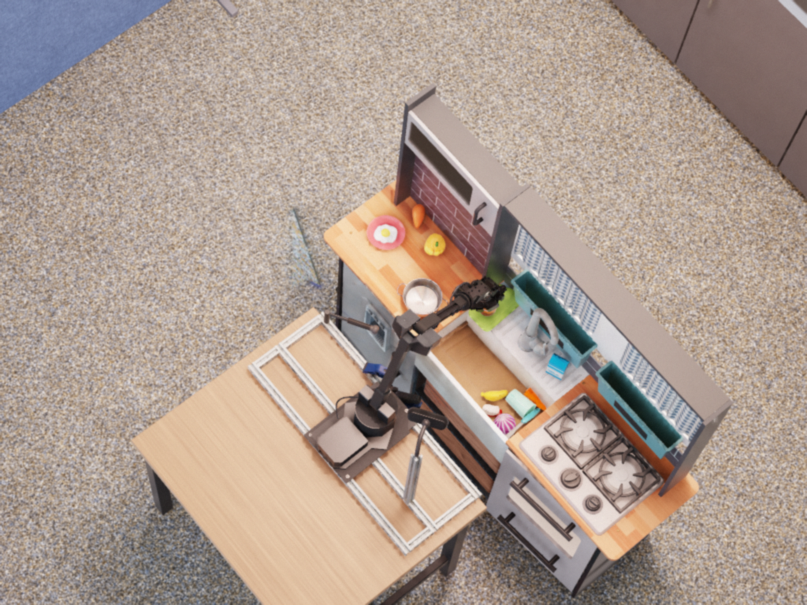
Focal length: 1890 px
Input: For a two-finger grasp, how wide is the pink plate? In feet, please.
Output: ~0.3 feet
